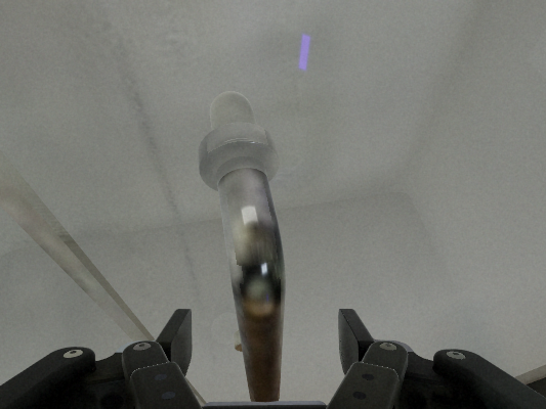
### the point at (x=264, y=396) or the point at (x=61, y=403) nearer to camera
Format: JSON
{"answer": "point at (x=61, y=403)"}

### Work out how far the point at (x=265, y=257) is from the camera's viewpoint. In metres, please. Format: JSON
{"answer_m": 0.134}

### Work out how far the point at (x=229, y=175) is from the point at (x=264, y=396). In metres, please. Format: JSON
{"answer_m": 0.154}

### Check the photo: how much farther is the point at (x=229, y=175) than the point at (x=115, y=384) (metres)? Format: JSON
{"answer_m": 0.037}

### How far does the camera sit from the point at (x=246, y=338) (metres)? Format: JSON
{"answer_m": 0.168}

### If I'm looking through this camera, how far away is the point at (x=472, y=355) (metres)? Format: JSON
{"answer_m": 0.113}

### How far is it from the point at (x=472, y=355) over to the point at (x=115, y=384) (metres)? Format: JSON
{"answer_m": 0.105}

